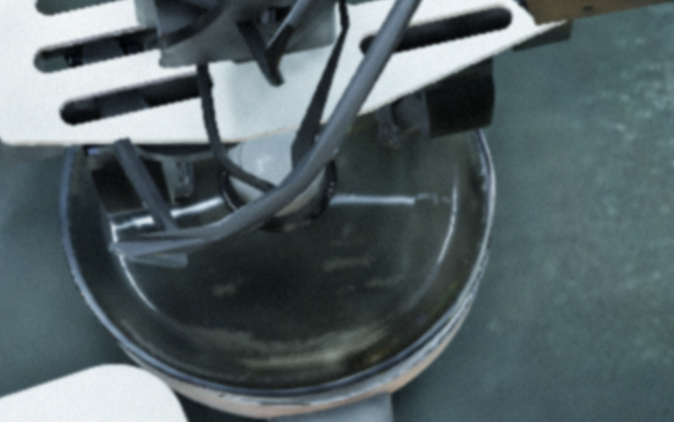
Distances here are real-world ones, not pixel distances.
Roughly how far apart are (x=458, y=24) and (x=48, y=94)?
0.351 feet

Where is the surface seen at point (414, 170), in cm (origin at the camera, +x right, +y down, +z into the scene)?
(2.1, -1.1, 129.6)

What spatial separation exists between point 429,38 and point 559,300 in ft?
0.500

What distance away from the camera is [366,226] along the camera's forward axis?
1289mm

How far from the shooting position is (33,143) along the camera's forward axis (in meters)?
1.180

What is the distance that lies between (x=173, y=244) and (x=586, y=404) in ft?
0.996

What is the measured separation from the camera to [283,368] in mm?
1279

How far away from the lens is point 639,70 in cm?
136.0

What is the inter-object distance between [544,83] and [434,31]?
0.531ft

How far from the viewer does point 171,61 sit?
1.121 meters

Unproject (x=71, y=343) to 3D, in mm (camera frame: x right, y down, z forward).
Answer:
(-75, 37, 1328)

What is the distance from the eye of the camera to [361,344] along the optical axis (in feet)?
4.199

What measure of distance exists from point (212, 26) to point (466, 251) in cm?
21.2

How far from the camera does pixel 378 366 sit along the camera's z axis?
4.212ft

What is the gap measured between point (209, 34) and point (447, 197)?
0.203m

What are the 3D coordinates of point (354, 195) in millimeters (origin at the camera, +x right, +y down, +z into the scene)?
(5, -4, 1292)

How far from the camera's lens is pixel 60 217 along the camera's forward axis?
4.274 feet

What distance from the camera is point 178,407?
128.2cm
